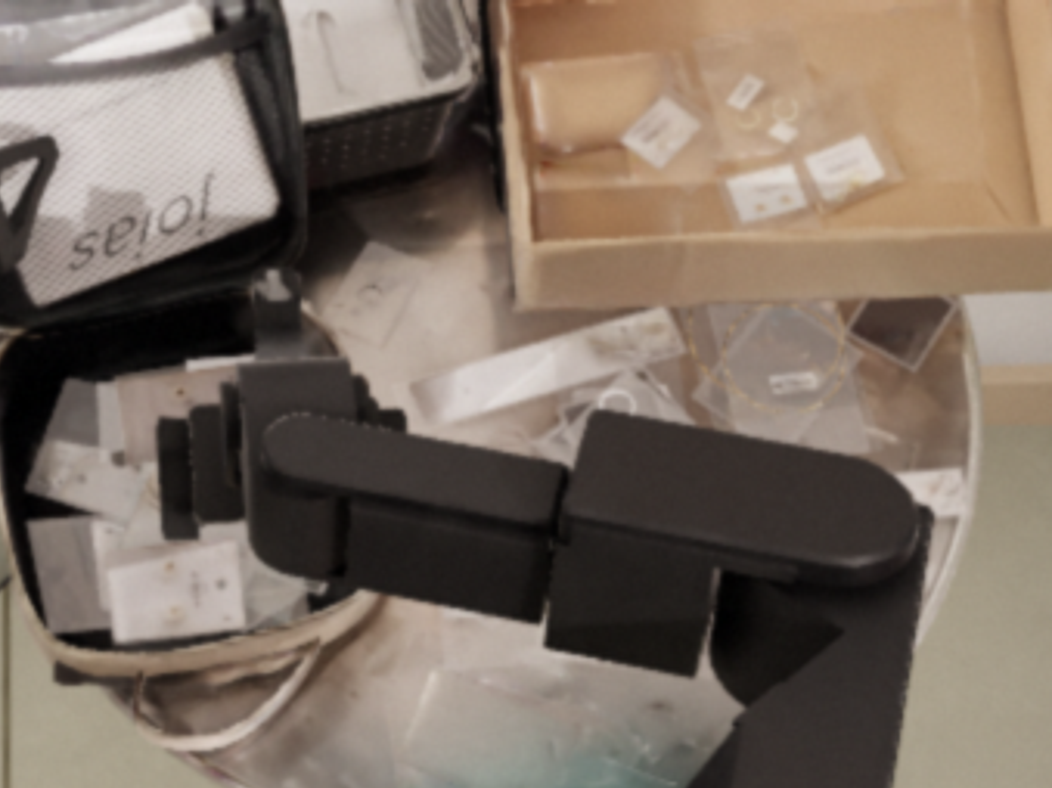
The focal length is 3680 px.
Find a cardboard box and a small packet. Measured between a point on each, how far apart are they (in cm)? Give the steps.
Cardboard box: pixel (594, 203), depth ≈ 215.6 cm
Small packet: pixel (690, 134), depth ≈ 216.8 cm
Offset in the image plane ≈ 7.2 cm
Depth offset = 216.8 - 215.6 = 1.2 cm
Total distance = √(offset in the image plane² + depth offset²) = √(7.2² + 1.2²) = 7.3 cm
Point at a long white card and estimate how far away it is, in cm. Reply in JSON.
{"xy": [488, 392], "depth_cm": 223.2}
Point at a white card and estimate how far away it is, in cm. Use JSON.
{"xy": [584, 367], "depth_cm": 223.7}
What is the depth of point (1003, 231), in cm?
206.5
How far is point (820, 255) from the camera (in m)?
2.083
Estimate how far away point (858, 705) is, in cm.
169.0
